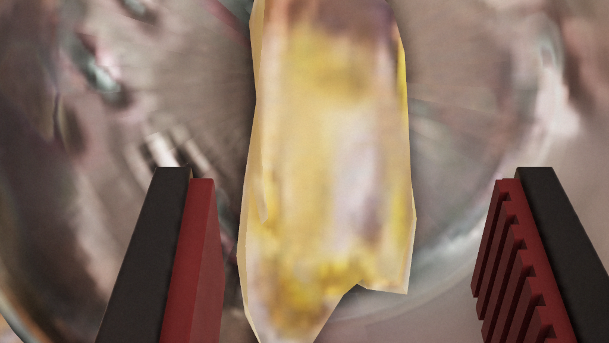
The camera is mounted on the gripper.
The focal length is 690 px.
Range to the wrapped sweet at pixel (297, 184) (mm)? Just the number.
Answer:
135
Guess how far the surface at (294, 12) is from the lens. Give it in mm. Just the number.
Answer:
131
For this image, determine the depth of the surface at (455, 212). Give it in mm. Just the number.
Answer:
154
How far is the surface at (59, 50) from where the picture was taken (mm)? Just the number.
Answer:
148
Tell me the distance between the surface at (60, 320) and the wrapped sweet at pixel (297, 184). Give it in mm. Just the number.
Answer:
55
What is the depth value of the surface at (205, 13) (mm)? Just the number.
Answer:
147
The surface at (60, 320) is how far from the camera (mm)? Just the number.
Answer:
140
